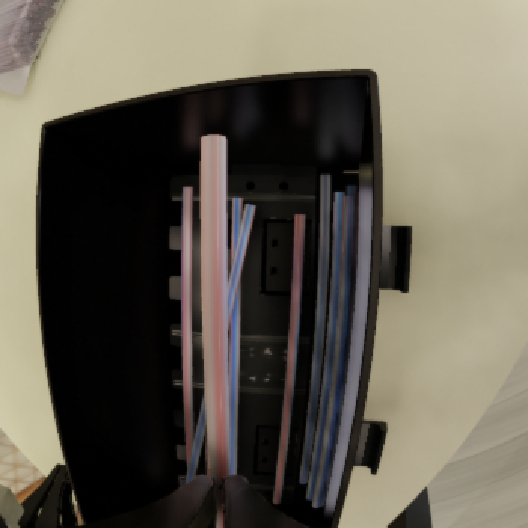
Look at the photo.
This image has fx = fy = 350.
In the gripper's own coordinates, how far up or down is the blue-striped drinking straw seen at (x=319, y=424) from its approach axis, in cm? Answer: 2 cm down
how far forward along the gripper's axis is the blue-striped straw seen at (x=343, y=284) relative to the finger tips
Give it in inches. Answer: Approximately 3 in
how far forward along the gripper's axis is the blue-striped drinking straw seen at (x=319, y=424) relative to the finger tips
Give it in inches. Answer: Approximately 4 in
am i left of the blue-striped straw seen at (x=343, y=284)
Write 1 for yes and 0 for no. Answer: 1
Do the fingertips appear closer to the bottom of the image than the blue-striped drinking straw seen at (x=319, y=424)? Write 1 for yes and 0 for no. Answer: 1
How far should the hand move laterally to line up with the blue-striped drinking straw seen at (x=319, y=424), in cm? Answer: 5 cm right
